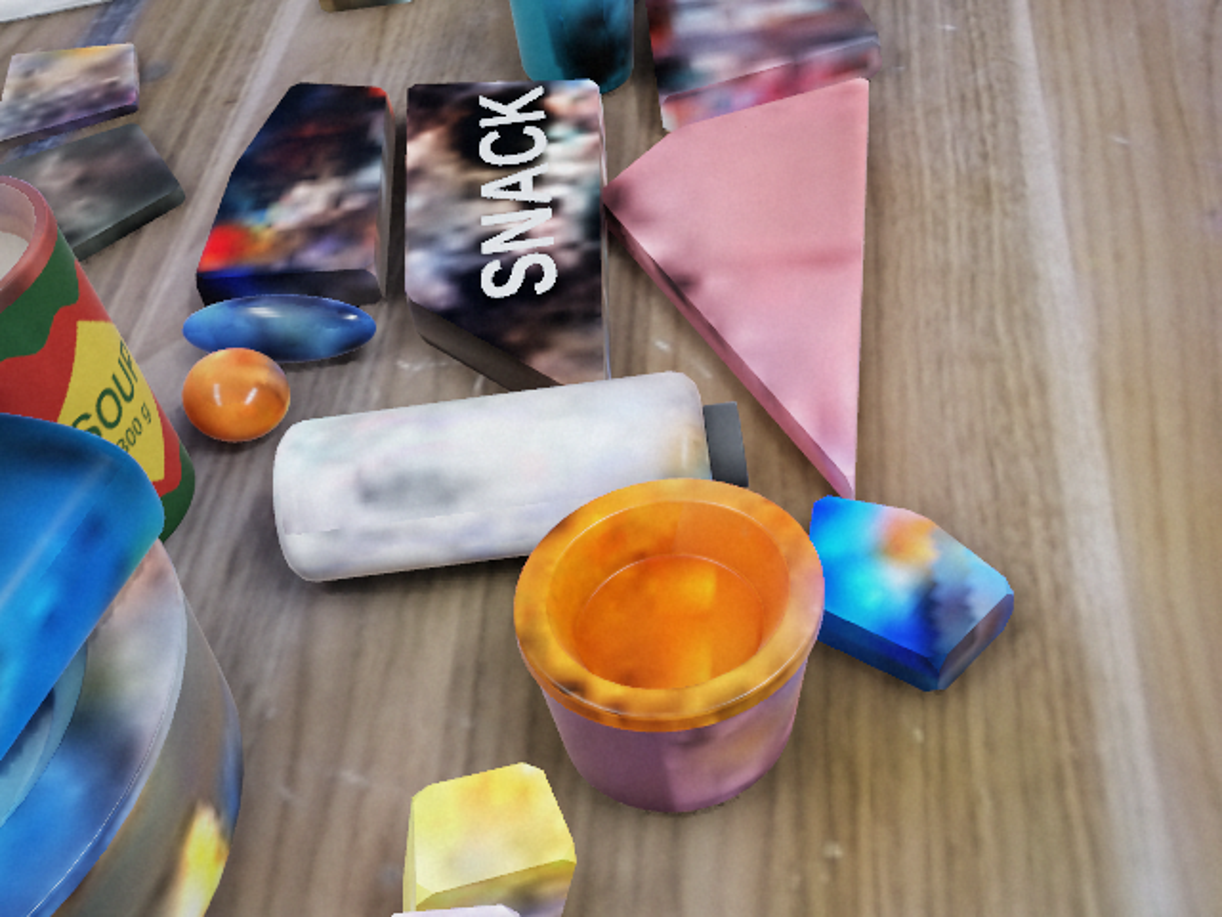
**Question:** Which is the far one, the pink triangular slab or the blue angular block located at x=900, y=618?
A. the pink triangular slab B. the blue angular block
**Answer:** A.

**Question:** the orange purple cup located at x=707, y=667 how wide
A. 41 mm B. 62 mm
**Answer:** B.

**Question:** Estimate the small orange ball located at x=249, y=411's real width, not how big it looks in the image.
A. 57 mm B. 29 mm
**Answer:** B.

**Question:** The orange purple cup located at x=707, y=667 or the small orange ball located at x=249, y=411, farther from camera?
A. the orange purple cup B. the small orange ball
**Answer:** B.

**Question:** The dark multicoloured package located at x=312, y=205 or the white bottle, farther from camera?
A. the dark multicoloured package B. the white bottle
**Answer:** A.

